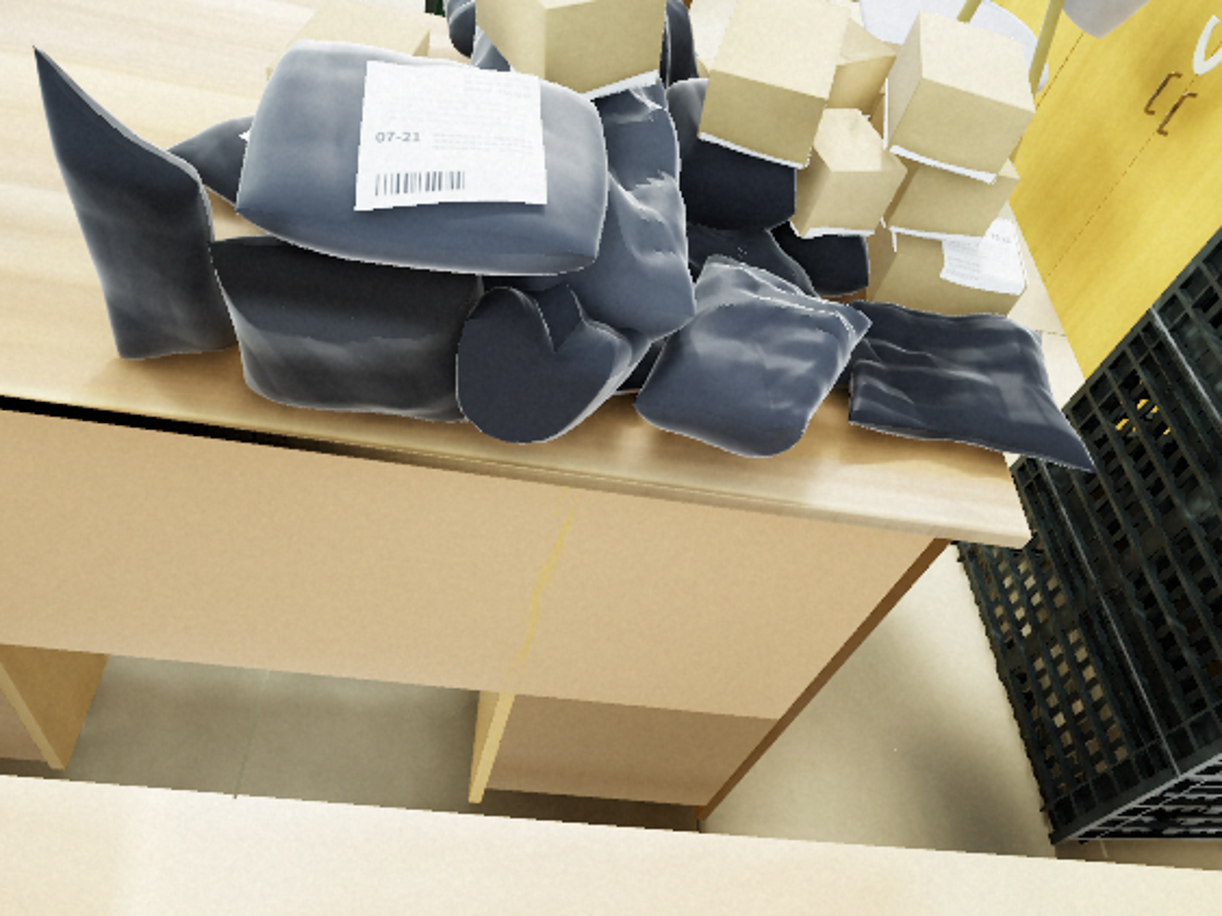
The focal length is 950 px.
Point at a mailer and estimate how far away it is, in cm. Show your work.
Position in the image: (426, 137)
Endpoints: (250, 132), (607, 197)
Apparent size = √((607 - 250)² + (197 - 132)²) = 363 px
Physical size ≈ 20.3 cm
Distance from the camera = focal length · physical size / apparent size = 950 · 20.3 / 363 = 53.1 cm
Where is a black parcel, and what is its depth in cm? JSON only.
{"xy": [849, 252], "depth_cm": 81.2}
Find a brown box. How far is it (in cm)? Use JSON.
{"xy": [943, 107], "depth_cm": 72.7}
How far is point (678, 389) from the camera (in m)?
0.617
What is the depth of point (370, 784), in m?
1.201
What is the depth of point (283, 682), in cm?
126.1
